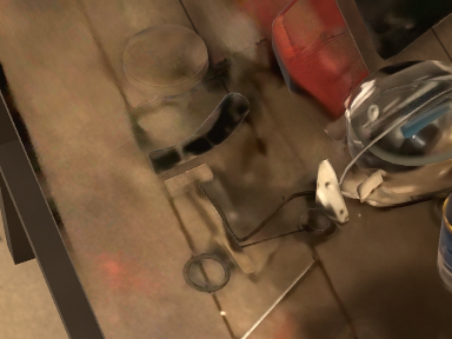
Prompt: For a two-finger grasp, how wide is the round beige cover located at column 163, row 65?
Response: I'd say 12 centimeters.

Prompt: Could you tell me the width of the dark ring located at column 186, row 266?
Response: My estimate is 6 centimeters.

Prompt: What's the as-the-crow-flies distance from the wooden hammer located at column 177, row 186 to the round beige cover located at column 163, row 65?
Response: Approximately 21 centimeters.

